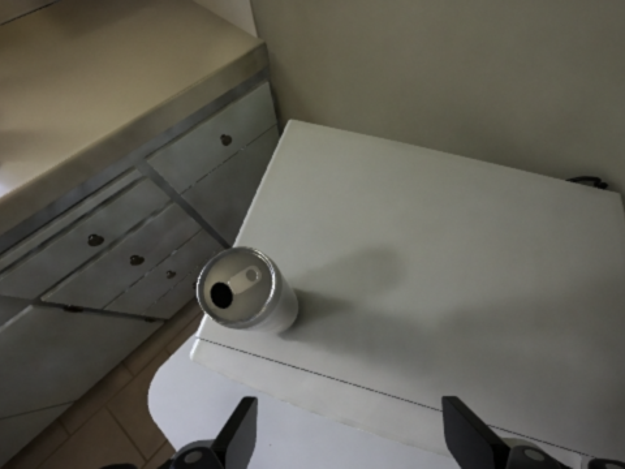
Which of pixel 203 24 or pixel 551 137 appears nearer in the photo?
pixel 551 137

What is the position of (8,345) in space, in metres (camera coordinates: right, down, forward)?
(-0.805, 0.299, 0.746)

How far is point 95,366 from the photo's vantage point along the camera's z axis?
1.103m

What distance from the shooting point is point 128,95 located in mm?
617

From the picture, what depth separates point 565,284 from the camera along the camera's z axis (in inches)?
12.07

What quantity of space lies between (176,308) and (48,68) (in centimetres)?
95.4

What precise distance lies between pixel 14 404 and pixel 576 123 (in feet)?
5.352

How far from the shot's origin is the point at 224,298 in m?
0.181

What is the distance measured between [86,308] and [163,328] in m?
0.528

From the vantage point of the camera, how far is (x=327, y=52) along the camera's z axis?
0.565m

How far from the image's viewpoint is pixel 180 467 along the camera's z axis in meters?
0.075

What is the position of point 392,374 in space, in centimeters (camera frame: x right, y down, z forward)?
(9.2, 15.7, 28.2)

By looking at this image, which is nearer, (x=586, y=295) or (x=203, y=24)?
(x=586, y=295)

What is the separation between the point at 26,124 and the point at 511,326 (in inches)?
37.79

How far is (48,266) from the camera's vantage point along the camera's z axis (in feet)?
2.217

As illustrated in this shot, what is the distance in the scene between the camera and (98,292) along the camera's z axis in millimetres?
846

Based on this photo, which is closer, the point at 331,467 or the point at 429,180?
the point at 429,180

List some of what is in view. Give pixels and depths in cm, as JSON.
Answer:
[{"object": "tall silver soda can", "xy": [267, 302], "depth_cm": 17.4}]
